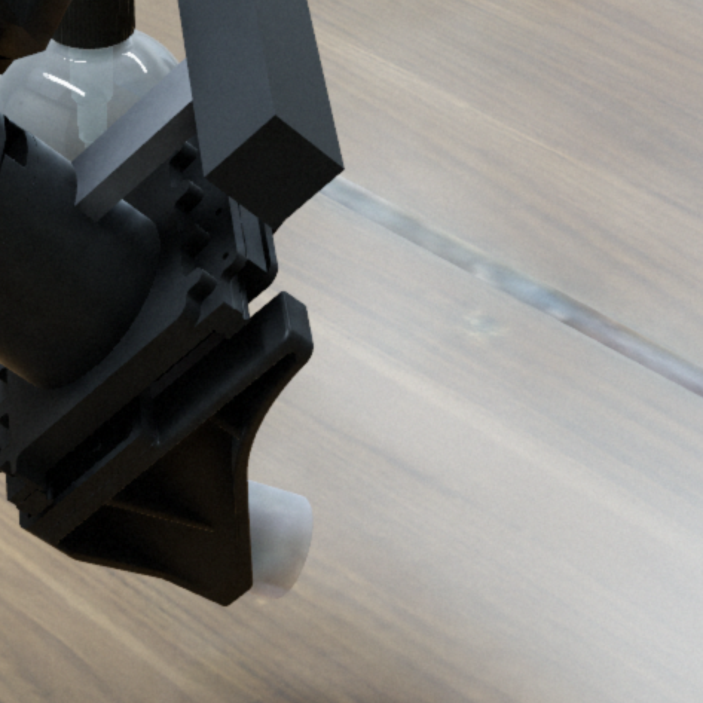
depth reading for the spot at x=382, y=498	88 cm.
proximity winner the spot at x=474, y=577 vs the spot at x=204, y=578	The spot at x=204, y=578.
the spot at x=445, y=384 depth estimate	93 cm.
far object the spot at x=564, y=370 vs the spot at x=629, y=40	The spot at x=629, y=40.
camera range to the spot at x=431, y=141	108 cm.
